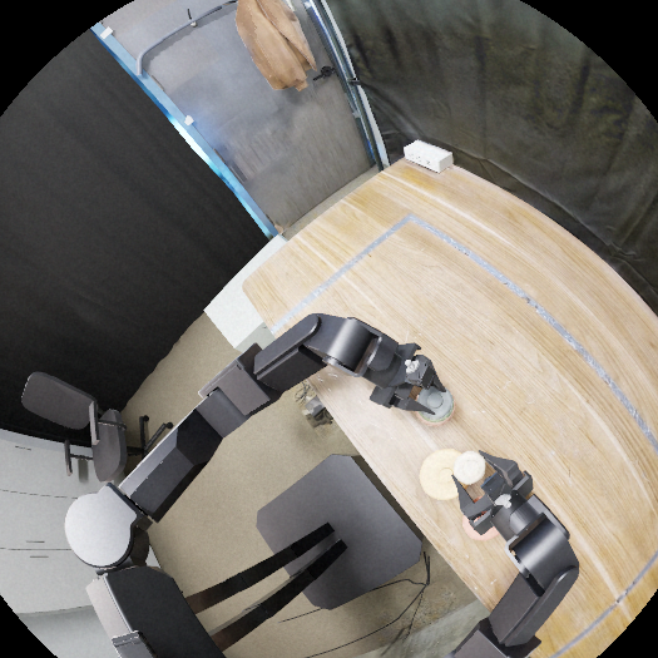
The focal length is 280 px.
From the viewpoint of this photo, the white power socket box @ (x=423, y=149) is 70 cm away.
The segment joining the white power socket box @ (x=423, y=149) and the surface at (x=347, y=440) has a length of 130 cm.
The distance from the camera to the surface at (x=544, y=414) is 39 cm.
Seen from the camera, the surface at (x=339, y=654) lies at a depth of 77 cm.
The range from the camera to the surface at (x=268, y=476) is 139 cm.
